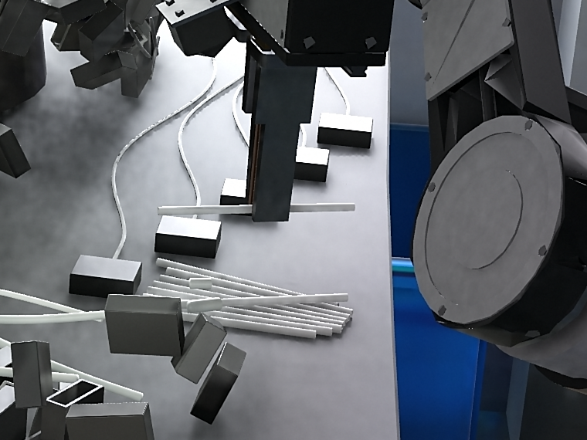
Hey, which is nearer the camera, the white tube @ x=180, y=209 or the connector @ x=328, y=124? The white tube
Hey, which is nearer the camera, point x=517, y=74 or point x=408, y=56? Point x=517, y=74
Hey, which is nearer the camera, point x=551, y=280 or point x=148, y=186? Point x=551, y=280
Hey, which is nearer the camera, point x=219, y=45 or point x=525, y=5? Point x=525, y=5
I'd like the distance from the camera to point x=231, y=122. 134.1 centimetres
